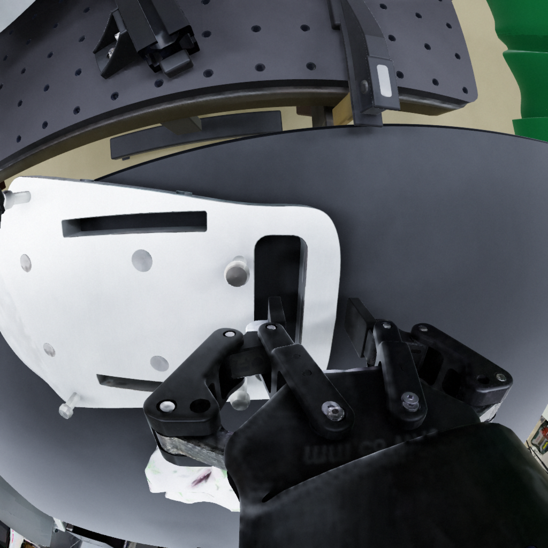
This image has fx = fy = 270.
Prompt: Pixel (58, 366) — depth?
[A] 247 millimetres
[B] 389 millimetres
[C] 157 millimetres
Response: C

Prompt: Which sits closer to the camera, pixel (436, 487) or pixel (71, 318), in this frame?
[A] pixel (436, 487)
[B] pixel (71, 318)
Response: A

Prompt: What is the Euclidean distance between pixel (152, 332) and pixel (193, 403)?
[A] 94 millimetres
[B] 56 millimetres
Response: A

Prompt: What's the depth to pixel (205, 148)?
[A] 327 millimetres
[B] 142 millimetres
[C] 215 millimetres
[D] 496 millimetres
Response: B

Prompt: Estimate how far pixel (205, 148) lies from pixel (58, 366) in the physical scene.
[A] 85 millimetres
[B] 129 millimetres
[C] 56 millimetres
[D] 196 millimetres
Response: D

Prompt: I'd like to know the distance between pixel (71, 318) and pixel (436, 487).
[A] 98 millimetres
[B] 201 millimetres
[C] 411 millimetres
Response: B

